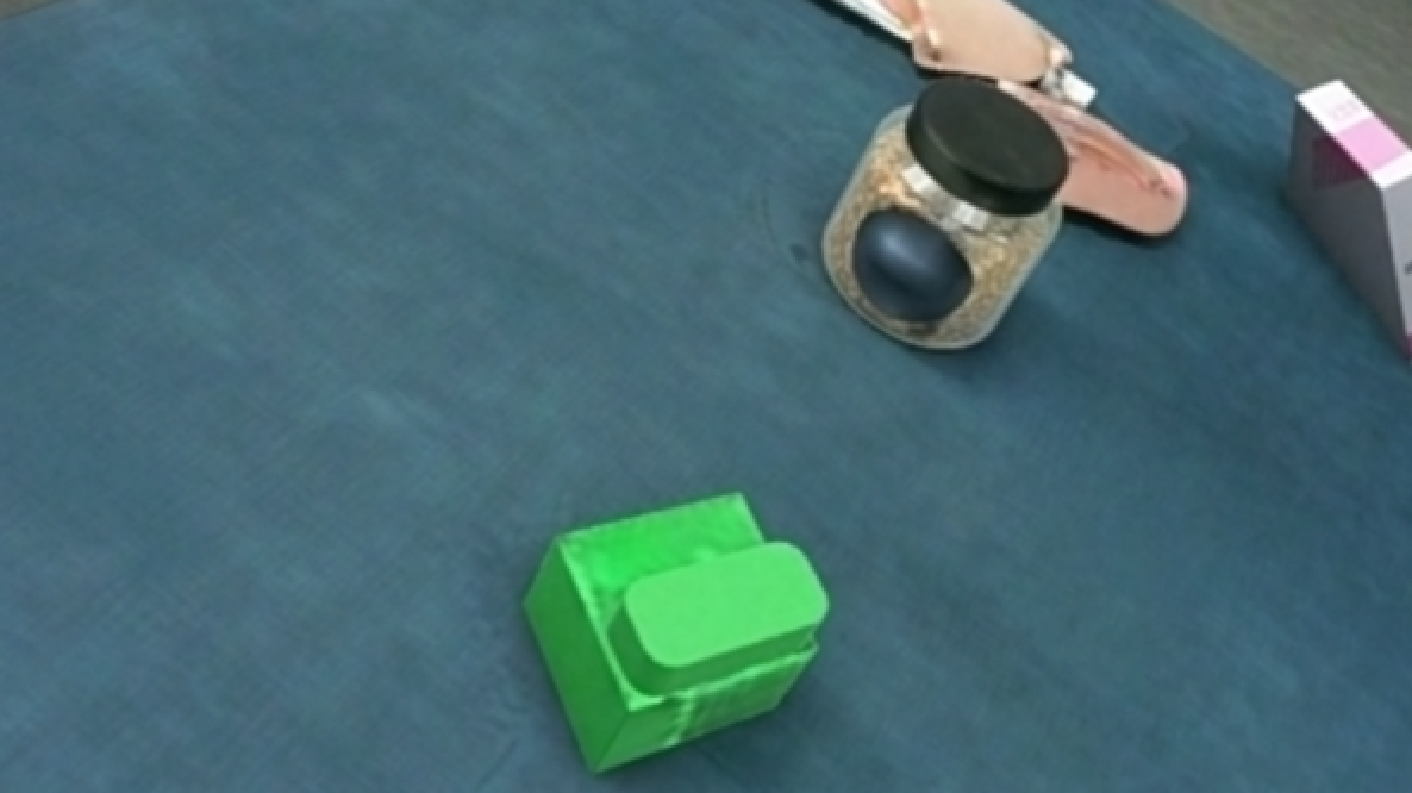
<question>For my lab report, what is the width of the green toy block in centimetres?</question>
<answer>About 8.0 cm across.</answer>
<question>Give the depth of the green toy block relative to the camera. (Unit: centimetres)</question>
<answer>Roughly 37.4 cm.</answer>
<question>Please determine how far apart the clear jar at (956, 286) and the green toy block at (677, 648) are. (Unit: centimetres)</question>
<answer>It's about 21.6 cm.</answer>
